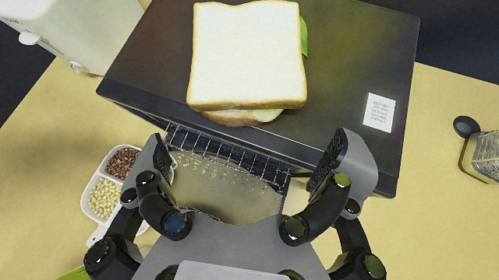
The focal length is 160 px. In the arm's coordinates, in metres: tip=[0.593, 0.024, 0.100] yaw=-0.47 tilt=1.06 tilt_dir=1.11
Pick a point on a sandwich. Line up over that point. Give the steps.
Sandwich: at (259, 68)
Spot straight below the gripper: (247, 138)
Error right in the picture ~ 0.009 m
Error up in the picture ~ 0.059 m
Picture right, in the arm's axes = (cos(yaw), sin(yaw)) = (cos(-0.47), sin(-0.47)) = (0.892, -0.453)
Picture up, in the arm's axes = (-sin(yaw), cos(yaw)) = (0.453, 0.892)
Move = error right * picture right + error up * picture up = 0.009 * (0.892, -0.453) + 0.059 * (0.453, 0.892) = (0.035, 0.049) m
New position = tip + move = (0.593, 0.024) + (0.035, 0.049) = (0.628, 0.073) m
Distance to move = sqrt(0.035**2 + 0.049**2) = 0.060 m
Already lined up (within 0.02 m)? 0.060 >= 0.02, so no
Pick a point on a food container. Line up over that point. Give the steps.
Food container: at (87, 211)
Spot straight below the gripper: (247, 138)
Error right in the picture ~ -0.322 m
Error up in the picture ~ -0.115 m
Picture right, in the arm's axes = (cos(yaw), sin(yaw)) = (cos(-0.47), sin(-0.47)) = (0.892, -0.453)
Picture up, in the arm's axes = (-sin(yaw), cos(yaw)) = (0.453, 0.892)
Move = error right * picture right + error up * picture up = -0.322 * (0.892, -0.453) + (-0.115) * (0.453, 0.892) = (-0.339, 0.043) m
New position = tip + move = (0.593, 0.024) + (-0.339, 0.043) = (0.254, 0.067) m
Distance to move = sqrt((-0.339)**2 + 0.043**2) = 0.342 m
Already lined up (within 0.02 m)? 0.342 >= 0.02, so no
